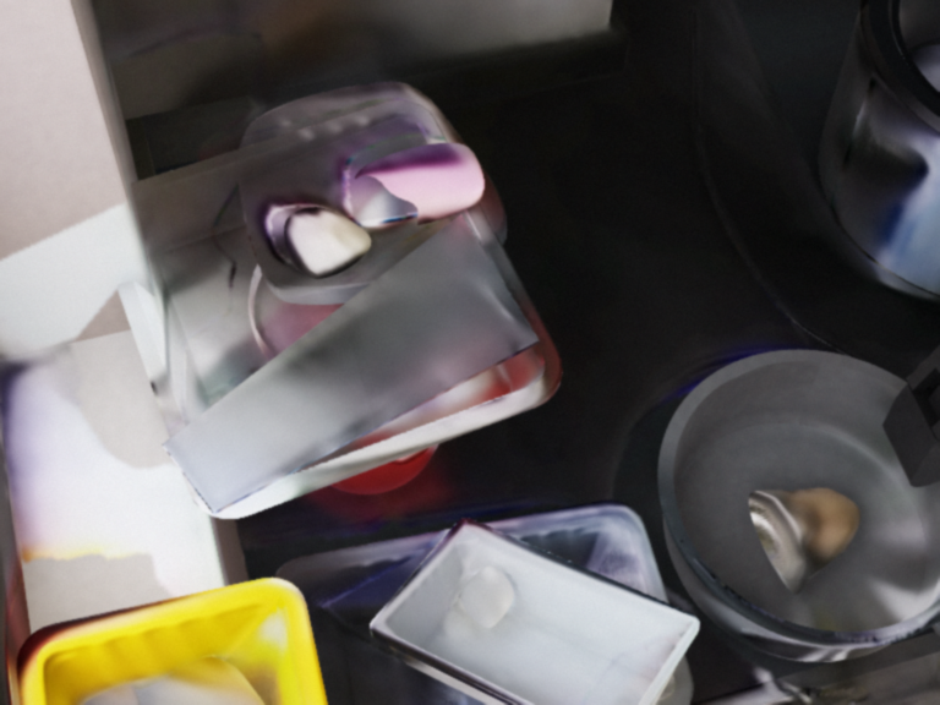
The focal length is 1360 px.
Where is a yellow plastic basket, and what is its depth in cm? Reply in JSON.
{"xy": [93, 648], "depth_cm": 59.0}
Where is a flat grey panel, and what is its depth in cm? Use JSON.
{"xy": [370, 364], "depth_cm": 67.5}
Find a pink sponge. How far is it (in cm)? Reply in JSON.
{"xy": [426, 185], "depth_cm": 73.3}
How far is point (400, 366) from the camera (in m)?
0.674
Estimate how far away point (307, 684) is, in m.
0.579
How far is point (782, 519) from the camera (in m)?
0.791
